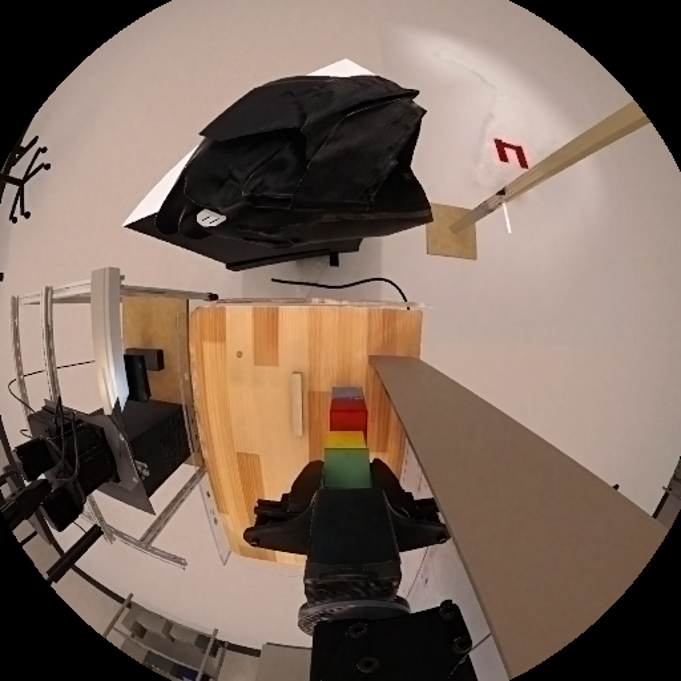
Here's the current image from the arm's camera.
the thin wooden stick at [298, 420] depth beyond the black jacket at [353, 174]	1.9 in
the red arch block at [341, 415] depth value	7.7 in
point [131, 351] observed depth	23.7 in
